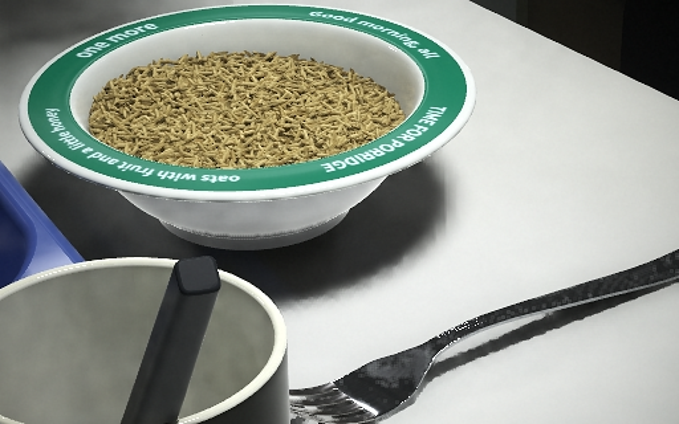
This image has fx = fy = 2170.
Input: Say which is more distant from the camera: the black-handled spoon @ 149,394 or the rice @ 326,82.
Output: rice
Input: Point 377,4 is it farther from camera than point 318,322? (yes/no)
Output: Yes
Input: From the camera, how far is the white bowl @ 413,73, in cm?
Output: 80.8
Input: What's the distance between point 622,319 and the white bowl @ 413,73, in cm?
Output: 13.3
